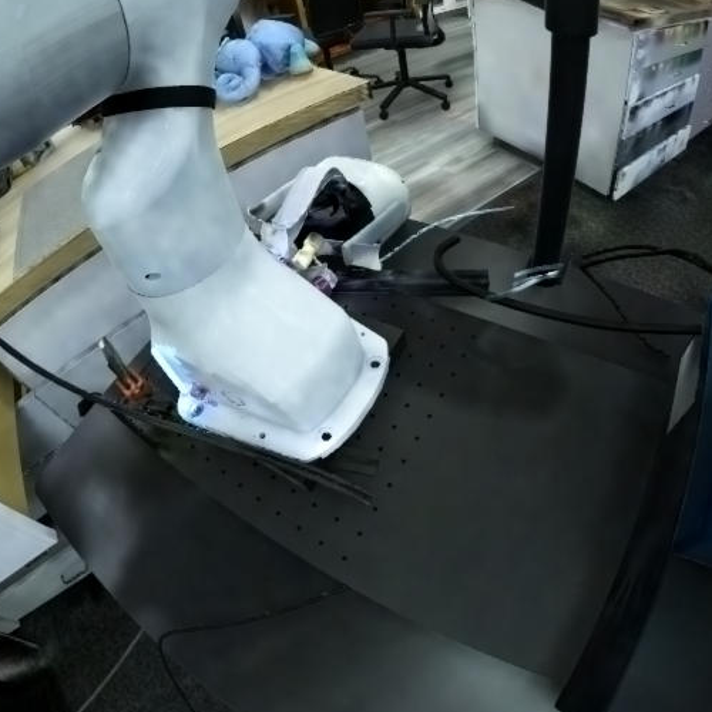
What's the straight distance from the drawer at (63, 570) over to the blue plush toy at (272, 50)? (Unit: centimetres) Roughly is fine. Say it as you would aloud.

One hundred thirty-six centimetres

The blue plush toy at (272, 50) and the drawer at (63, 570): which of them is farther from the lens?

The drawer

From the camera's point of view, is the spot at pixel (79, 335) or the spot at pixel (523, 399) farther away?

The spot at pixel (79, 335)

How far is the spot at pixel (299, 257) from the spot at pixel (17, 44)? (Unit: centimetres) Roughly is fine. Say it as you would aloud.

Thirty centimetres

